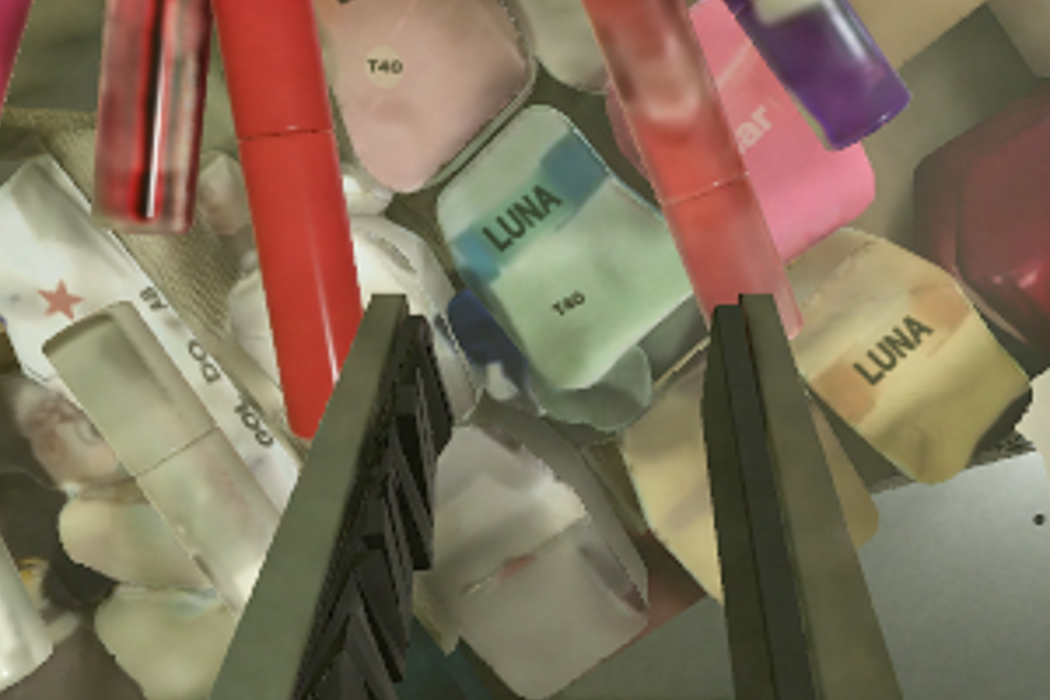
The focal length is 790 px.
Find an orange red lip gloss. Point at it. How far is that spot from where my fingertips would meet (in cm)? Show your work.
Where the fingertips would meet: at (574, 358), depth: about 9.6 cm
Orange red lip gloss: at (288, 232), depth: about 13.9 cm
Ahead = object depth - fingertip depth = 13.9 - 9.6 = 4.3 cm
Right of the fingertips: about -5.2 cm
Down from the fingertips: about -1.7 cm
Distance = sqrt(ahead^2 + right^2 + down^2) = sqrt(4.3^2 + (-5.2)^2 + (-1.7)^2) = 7.0 cm
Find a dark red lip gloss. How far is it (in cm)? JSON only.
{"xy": [176, 40], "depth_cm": 13.8}
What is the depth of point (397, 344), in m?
0.085
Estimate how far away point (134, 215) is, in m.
0.141
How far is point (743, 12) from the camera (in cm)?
13.5
